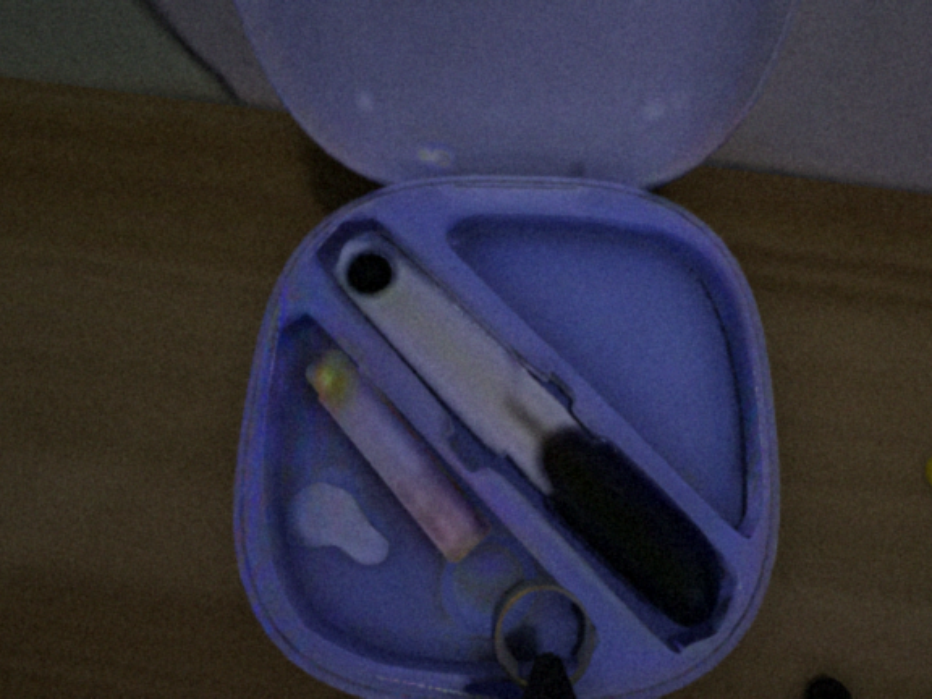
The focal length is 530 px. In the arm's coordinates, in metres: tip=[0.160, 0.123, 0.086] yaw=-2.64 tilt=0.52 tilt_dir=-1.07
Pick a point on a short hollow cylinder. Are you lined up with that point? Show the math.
Short hollow cylinder: at (583, 657)
Where the gripper would land: (545, 625)
Gap right in the image ≈ 0.007 m
Gap up in the image ≈ -0.005 m
Image right, in the arm's axes = (cos(yaw), sin(yaw)) = (cos(-2.64), sin(-2.64)) = (-0.877, -0.481)
Image up, in the arm's axes = (-sin(yaw), cos(yaw)) = (0.481, -0.877)
Move = gap right × image right + gap up × image up = 0.007 × (-0.877, -0.481) + (-0.005) × (0.481, -0.877) = (-0.009, 0.001) m
Goal = tip + move = (0.160, 0.123) + (-0.009, 0.001) = (0.151, 0.124) m
Distance to move = √((-0.009)² + 0.001²) = 0.009 m
Lined up (within 0.02 m)? 0.009 < 0.02, so yes
